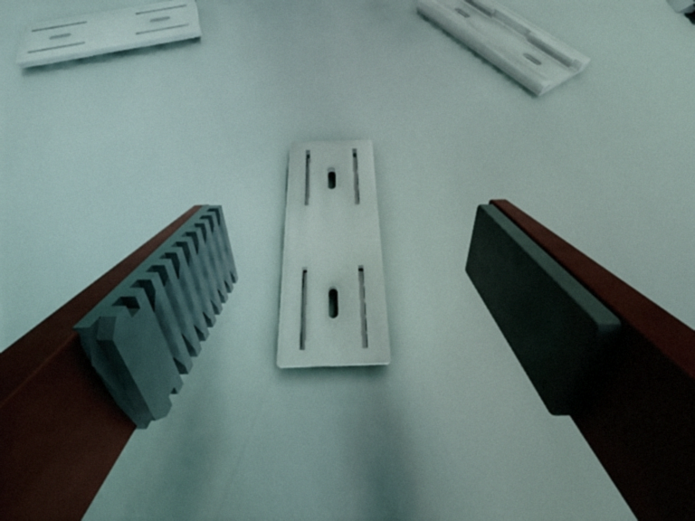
Would you say the end effector should go up or down, in its camera view, to point directly at the point at (377, 372)?
(A) down
(B) up
Answer:
A
Along the approach axis only, how far from the fingertips to the white slotted plate located at (346, 234)?
(A) 3.3 centimetres
(B) 5.4 centimetres
(C) 1.2 centimetres
(D) 2.0 centimetres
Answer:
B
Along the approach direction, how far is the point at (224, 317) past the fingertips?
(A) 5.4 centimetres
(B) 3.0 centimetres
(C) 0.9 centimetres
(D) 1.7 centimetres
Answer:
B
